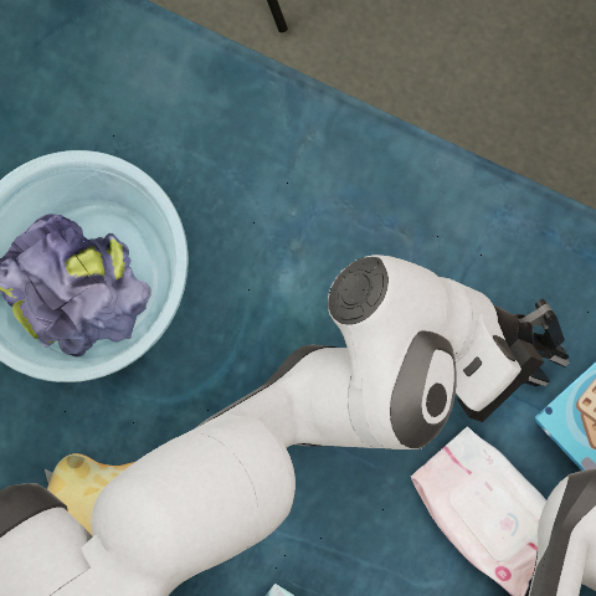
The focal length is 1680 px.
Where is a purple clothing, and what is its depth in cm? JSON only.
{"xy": [52, 268], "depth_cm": 181.2}
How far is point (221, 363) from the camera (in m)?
1.89
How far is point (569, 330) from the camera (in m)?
1.87
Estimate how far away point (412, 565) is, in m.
1.83
